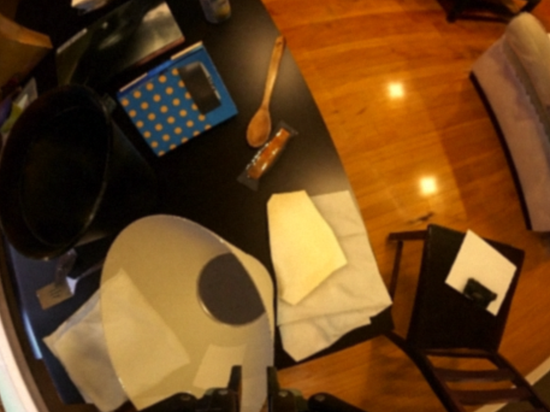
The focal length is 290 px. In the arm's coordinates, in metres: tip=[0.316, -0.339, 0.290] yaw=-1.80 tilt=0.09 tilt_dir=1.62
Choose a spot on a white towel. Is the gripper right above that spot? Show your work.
White towel: at (342, 288)
Spot straight below the gripper: (272, 294)
Offset right in the image ≈ 0.136 m
Offset up in the image ≈ -0.005 m (measured in the arm's xy plane; from this camera angle, the point appears above the landing spot)
Image right, in the arm's axes = (cos(yaw), sin(yaw)) = (cos(-1.80), sin(-1.80)) = (-0.227, -0.974)
Image up, in the arm's axes = (-sin(yaw), cos(yaw)) = (0.974, -0.227)
Move = offset right × image right + offset up × image up = 0.136 × (-0.227, -0.974) + (-0.005) × (0.974, -0.227) = (-0.036, -0.131) m
Target = tip + move = (0.316, -0.339) + (-0.036, -0.131) = (0.280, -0.470) m
Distance to move = √((-0.036)² + (-0.131)²) = 0.136 m
Lined up (within 0.02 m)? 0.136 ≥ 0.02, so no
